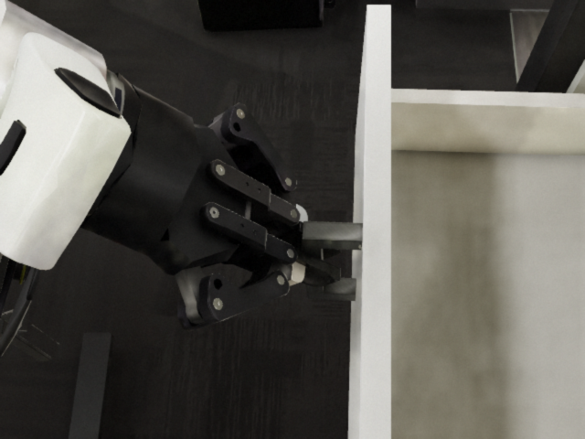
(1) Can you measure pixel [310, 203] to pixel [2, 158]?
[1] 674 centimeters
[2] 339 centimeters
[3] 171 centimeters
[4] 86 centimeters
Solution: 3
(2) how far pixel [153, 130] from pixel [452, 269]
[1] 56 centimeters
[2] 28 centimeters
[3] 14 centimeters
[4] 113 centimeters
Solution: 2
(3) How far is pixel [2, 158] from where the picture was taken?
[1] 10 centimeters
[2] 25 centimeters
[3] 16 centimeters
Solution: 2
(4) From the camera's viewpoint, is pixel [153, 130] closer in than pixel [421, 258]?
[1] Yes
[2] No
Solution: 1
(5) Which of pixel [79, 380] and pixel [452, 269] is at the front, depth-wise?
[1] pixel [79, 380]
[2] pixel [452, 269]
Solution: 2
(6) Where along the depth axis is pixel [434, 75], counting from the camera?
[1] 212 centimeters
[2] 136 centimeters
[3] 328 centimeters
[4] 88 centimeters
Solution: 1
